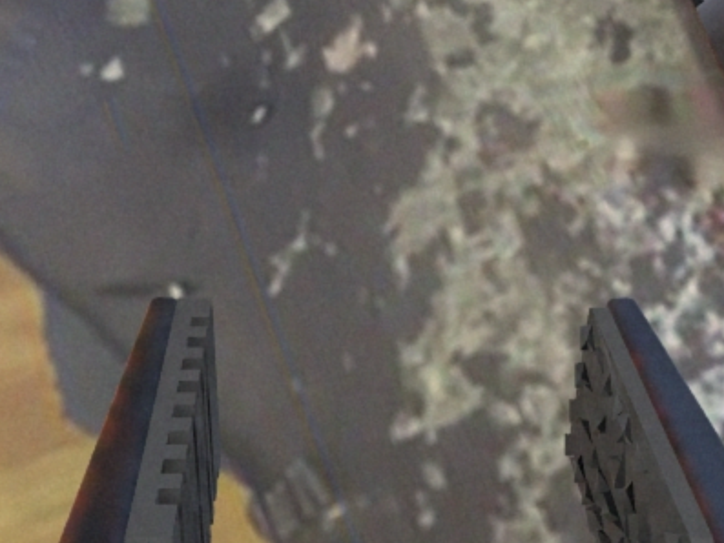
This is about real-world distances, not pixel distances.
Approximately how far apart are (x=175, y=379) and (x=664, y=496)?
0.160 feet

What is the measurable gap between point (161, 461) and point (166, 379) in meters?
0.01

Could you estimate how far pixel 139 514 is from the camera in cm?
9.0

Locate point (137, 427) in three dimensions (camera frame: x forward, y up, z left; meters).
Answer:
(0.100, -0.015, 0.022)

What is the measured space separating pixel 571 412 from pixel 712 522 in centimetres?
3.7

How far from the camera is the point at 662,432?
0.337 feet

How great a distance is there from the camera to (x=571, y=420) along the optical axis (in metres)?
0.13

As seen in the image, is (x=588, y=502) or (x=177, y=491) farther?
(x=588, y=502)

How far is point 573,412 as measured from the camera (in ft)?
0.42

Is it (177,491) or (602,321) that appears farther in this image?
(602,321)

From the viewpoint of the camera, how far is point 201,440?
11.0 centimetres

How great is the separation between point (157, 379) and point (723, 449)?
56mm

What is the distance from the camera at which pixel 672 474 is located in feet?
0.32

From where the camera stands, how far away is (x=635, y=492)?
106 mm

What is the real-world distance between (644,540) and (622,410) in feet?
0.05

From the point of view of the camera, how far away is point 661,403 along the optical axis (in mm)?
106

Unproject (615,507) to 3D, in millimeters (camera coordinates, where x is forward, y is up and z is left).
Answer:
(113, -25, -27)

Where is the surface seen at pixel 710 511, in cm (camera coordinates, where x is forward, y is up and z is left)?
(9.3, -2.1, -3.0)

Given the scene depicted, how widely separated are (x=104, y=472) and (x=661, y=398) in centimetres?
5.5

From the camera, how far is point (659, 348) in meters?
0.11
